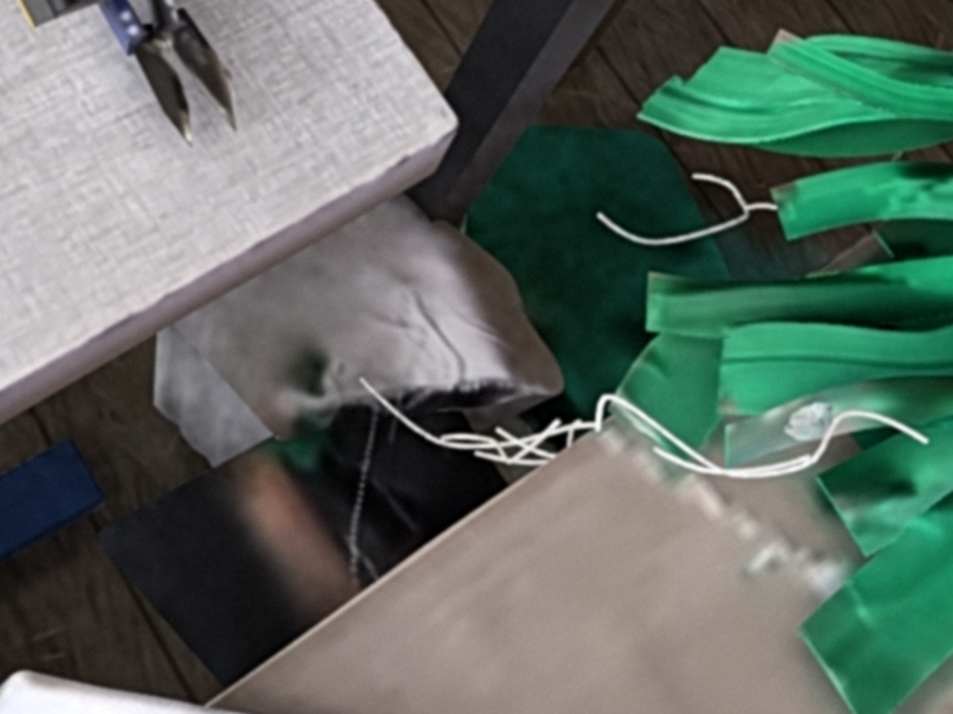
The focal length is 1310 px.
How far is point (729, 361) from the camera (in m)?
0.329
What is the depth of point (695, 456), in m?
0.316
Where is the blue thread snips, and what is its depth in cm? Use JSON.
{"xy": [202, 56], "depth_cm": 39.3}
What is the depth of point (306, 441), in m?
0.837
